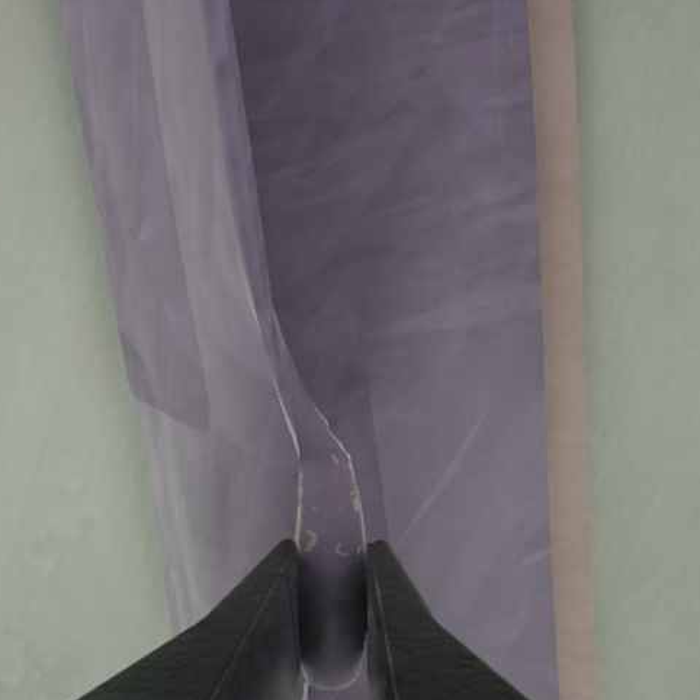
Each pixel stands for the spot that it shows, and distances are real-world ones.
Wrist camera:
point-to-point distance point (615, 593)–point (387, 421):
9 centimeters.
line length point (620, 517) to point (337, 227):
12 centimeters.
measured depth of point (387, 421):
26 centimeters.
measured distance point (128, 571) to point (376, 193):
14 centimeters.
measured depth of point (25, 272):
26 centimeters.
